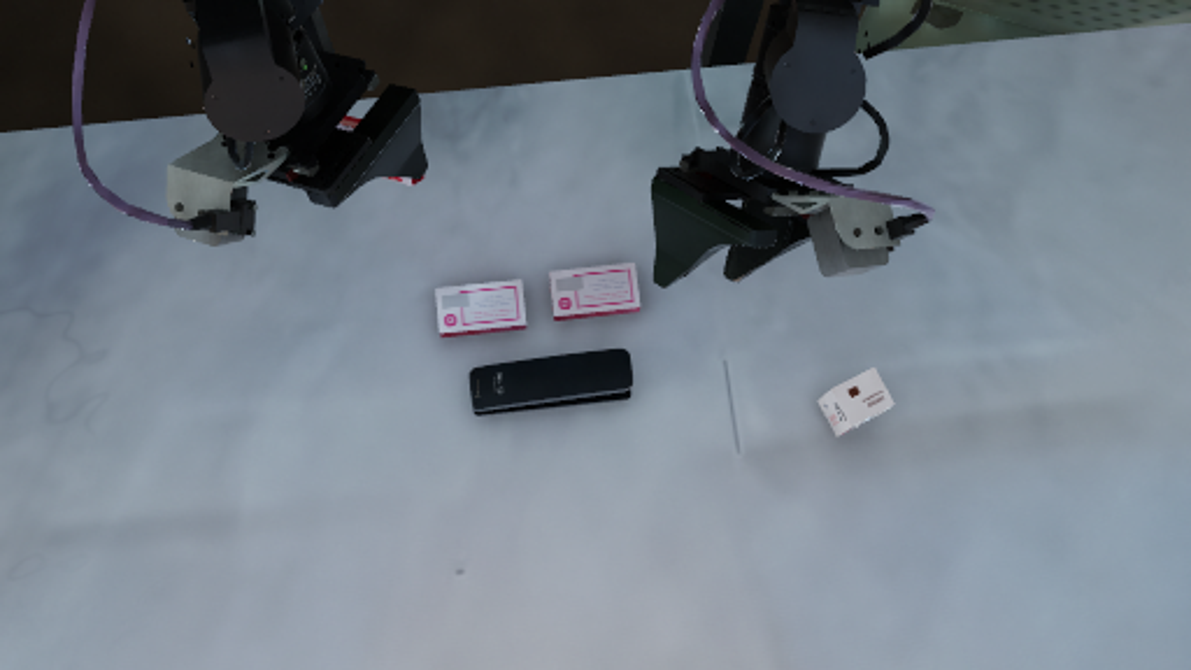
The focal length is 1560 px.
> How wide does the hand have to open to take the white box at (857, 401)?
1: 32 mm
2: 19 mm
1
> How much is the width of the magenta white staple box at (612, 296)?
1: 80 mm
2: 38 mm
2
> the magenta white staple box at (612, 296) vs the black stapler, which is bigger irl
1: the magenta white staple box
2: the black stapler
2
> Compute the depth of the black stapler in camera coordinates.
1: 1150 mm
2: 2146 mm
1
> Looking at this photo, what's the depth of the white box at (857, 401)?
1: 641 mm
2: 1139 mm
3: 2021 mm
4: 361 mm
2
